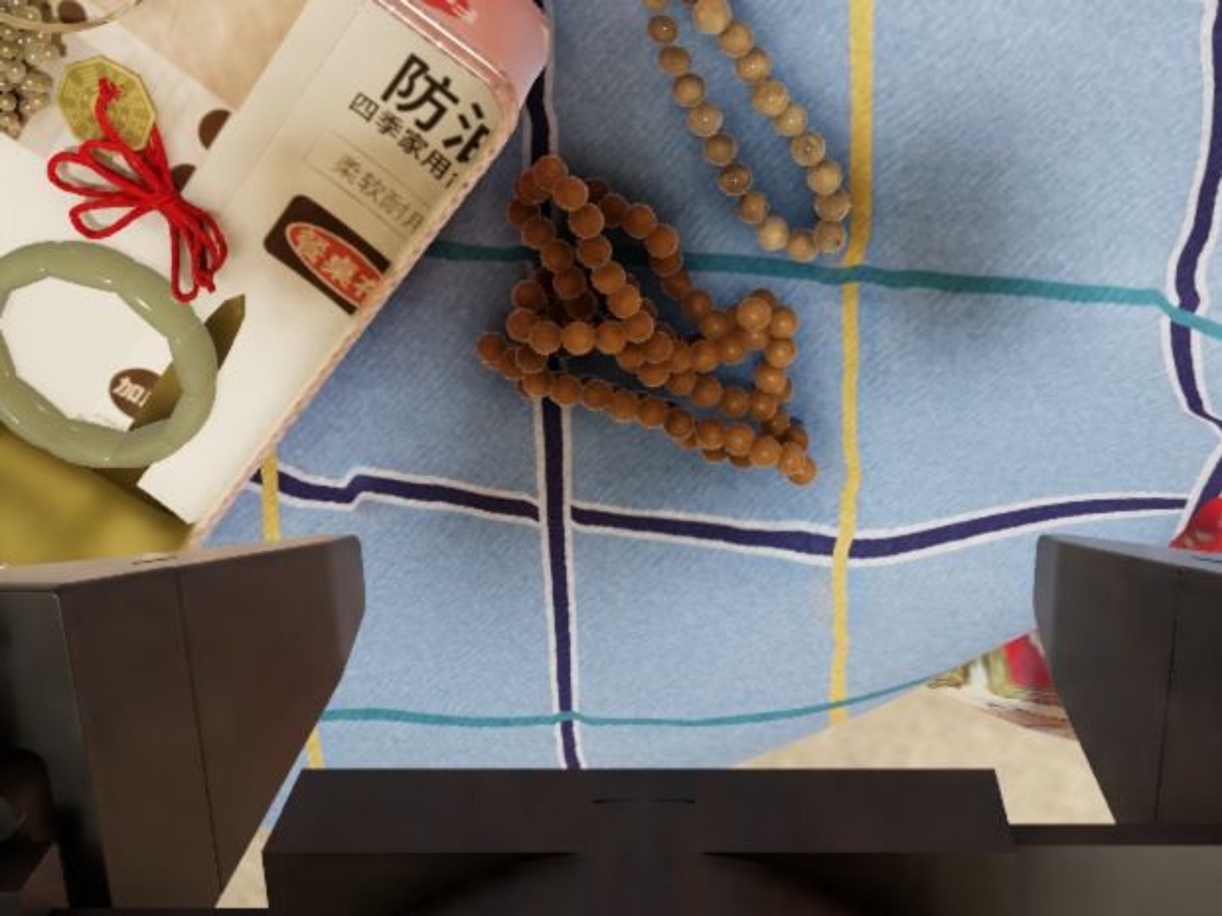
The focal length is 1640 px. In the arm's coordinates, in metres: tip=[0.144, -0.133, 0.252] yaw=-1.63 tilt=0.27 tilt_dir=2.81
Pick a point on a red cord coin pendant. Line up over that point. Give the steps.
Red cord coin pendant: at (101, 109)
Going straight down, the gripper lands at: (787, 7)
Error right in the image: about -0.167 m
Error up in the image: about -0.028 m
Image right, in the arm's axes = (cos(yaw), sin(yaw)) = (cos(-1.63), sin(-1.63)) = (-0.059, -0.998)
Image up, in the arm's axes = (-sin(yaw), cos(yaw)) = (0.998, -0.059)
Move = error right * image right + error up * image up = -0.167 * (-0.059, -0.998) + (-0.028) * (0.998, -0.059) = (-0.018, 0.168) m
New position = tip + move = (0.144, -0.133) + (-0.018, 0.168) = (0.126, 0.035) m
Distance to move = sqrt((-0.018)^2 + 0.168^2) = 0.169 m
Lined up before the move (within 0.02 m)? 0.169 >= 0.02, so no
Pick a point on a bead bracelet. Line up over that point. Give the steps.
Bead bracelet: at (798, 243)
Going straight down, the gripper lands at: (787, 7)
Error right in the image: about 0.003 m
Error up in the image: about -0.056 m
Image right, in the arm's axes = (cos(yaw), sin(yaw)) = (cos(-1.63), sin(-1.63)) = (-0.059, -0.998)
Image up, in the arm's axes = (-sin(yaw), cos(yaw)) = (0.998, -0.059)
Move = error right * image right + error up * image up = 0.003 * (-0.059, -0.998) + (-0.056) * (0.998, -0.059) = (-0.056, 0.000) m
New position = tip + move = (0.144, -0.133) + (-0.056, 0.000) = (0.088, -0.133) m
Distance to move = sqrt((-0.056)^2 + 0.000^2) = 0.056 m
Lined up before the move (within 0.02 m)? 0.056 >= 0.02, so no
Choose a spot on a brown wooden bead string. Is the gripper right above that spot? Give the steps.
Brown wooden bead string: at (522, 364)
Going straight down, the gripper lands at: (787, 7)
Error right in the image: about -0.066 m
Error up in the image: about -0.087 m
Image right, in the arm's axes = (cos(yaw), sin(yaw)) = (cos(-1.63), sin(-1.63)) = (-0.059, -0.998)
Image up, in the arm's axes = (-sin(yaw), cos(yaw)) = (0.998, -0.059)
Move = error right * image right + error up * image up = -0.066 * (-0.059, -0.998) + (-0.087) * (0.998, -0.059) = (-0.083, 0.071) m
New position = tip + move = (0.144, -0.133) + (-0.083, 0.071) = (0.061, -0.062) m
Distance to move = sqrt((-0.083)^2 + 0.071^2) = 0.109 m
Lined up (within 0.02 m)? 0.109 >= 0.02, so no
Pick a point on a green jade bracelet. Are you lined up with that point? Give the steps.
Green jade bracelet: at (198, 405)
Going straight down, the gripper lands at: (787, 7)
Error right in the image: about -0.156 m
Error up in the image: about -0.107 m
Image right, in the arm's axes = (cos(yaw), sin(yaw)) = (cos(-1.63), sin(-1.63)) = (-0.059, -0.998)
Image up, in the arm's axes = (-sin(yaw), cos(yaw)) = (0.998, -0.059)
Move = error right * image right + error up * image up = -0.156 * (-0.059, -0.998) + (-0.107) * (0.998, -0.059) = (-0.098, 0.162) m
New position = tip + move = (0.144, -0.133) + (-0.098, 0.162) = (0.046, 0.029) m
Distance to move = sqrt((-0.098)^2 + 0.162^2) = 0.189 m
Lined up (within 0.02 m)? 0.189 >= 0.02, so no
